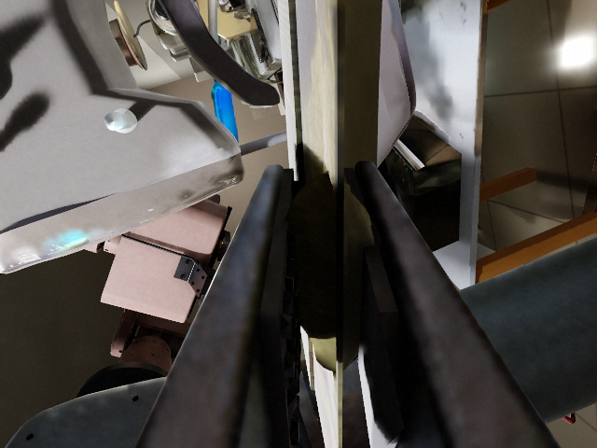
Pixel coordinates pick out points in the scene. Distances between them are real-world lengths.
Between pixel (271,135) and pixel (129,420), the distance is 38.4 centimetres.
Seen from the camera, pixel (83,54) lies at a depth of 22.2 centimetres.
Measured from the camera, the closer of pixel (271,135) and pixel (159,110) is pixel (159,110).
